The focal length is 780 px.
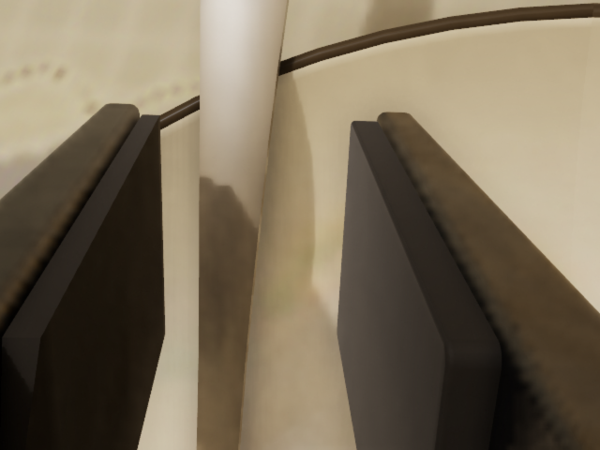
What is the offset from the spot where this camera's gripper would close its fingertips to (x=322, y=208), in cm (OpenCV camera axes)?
(0.9, -0.3, 2.0)

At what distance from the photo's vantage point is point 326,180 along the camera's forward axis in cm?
11.3

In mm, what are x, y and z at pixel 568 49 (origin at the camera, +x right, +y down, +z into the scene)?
(35, -23, 101)

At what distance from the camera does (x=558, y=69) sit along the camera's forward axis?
103 mm

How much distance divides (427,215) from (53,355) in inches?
1.19

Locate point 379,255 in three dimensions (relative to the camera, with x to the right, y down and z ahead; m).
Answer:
(0.007, 0.003, 0.066)

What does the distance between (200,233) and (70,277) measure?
0.055 m

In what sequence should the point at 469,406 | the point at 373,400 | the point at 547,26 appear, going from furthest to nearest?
1. the point at 547,26
2. the point at 373,400
3. the point at 469,406

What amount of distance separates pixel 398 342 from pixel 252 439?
0.063 meters

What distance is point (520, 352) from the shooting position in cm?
4.0

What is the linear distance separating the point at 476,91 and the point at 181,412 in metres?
0.063

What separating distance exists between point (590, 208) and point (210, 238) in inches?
2.10

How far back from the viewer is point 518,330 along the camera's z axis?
0.042 m

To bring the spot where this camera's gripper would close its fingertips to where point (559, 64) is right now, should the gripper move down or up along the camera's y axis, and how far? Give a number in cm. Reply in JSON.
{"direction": "up", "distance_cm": 2.2}

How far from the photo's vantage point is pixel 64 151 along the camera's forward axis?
69 millimetres

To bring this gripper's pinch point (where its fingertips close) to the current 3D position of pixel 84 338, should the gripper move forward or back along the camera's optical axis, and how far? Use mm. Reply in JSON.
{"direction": "back", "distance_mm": 42}

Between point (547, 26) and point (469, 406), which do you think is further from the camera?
point (547, 26)

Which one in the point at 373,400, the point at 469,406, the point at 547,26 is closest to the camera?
the point at 469,406

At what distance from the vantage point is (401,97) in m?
0.107

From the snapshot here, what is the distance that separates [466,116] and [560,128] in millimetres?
13

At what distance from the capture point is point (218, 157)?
10.1 centimetres

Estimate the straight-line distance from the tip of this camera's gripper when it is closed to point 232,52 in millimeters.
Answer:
24

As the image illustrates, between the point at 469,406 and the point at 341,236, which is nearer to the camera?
the point at 469,406

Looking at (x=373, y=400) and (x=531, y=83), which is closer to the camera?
(x=373, y=400)

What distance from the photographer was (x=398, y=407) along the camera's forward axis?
55 millimetres

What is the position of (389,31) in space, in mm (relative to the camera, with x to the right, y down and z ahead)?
(12, -26, 102)

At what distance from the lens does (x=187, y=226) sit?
112 millimetres
